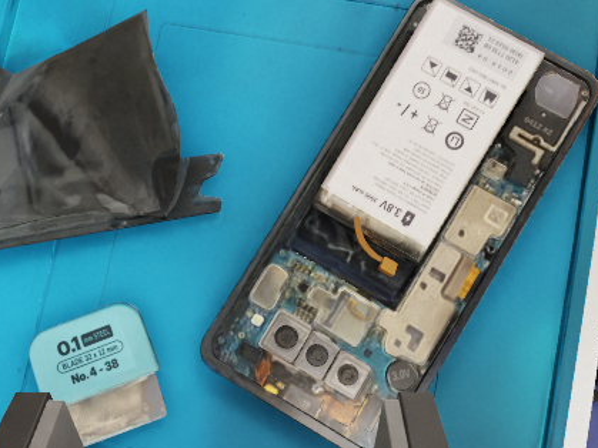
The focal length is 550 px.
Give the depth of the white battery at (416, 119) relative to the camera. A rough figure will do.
7 inches

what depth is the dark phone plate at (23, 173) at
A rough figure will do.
7 inches

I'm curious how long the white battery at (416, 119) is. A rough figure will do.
3 inches

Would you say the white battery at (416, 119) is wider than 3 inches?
no

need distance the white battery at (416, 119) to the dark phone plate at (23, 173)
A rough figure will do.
5 inches

